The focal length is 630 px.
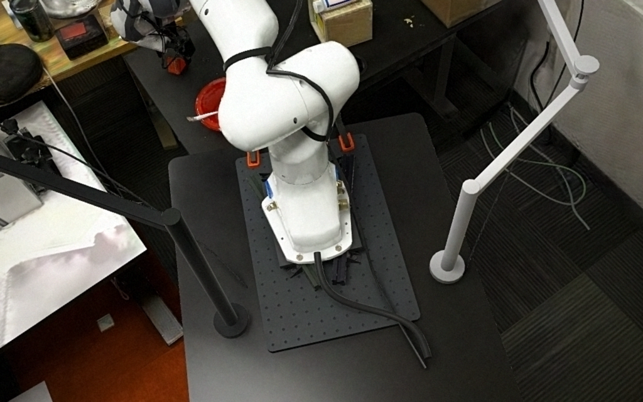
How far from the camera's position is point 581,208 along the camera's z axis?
92.85 inches

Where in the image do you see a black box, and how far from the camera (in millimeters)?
(73, 38), 1814 millimeters

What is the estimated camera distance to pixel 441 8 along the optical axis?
71.47 inches

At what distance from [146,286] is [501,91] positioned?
160.6cm

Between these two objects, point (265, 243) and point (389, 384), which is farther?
point (265, 243)

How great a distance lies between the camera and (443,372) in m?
1.18

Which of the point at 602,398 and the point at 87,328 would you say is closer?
the point at 602,398

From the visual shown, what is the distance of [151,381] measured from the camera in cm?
213.1

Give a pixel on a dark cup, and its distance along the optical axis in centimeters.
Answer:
(45, 30), 184.8 centimeters

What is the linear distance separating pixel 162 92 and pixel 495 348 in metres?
1.15

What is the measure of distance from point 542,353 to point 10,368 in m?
1.82

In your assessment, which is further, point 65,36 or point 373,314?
point 65,36

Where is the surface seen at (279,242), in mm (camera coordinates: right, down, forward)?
(-85, 85, 1277)

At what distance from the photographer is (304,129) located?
1.10 meters

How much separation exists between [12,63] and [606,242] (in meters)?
2.04

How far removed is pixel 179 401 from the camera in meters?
2.10

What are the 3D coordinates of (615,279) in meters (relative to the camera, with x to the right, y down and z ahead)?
(1.036, 0.278, 2.219)

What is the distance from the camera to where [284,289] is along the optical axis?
1266mm

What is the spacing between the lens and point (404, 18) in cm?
187.3
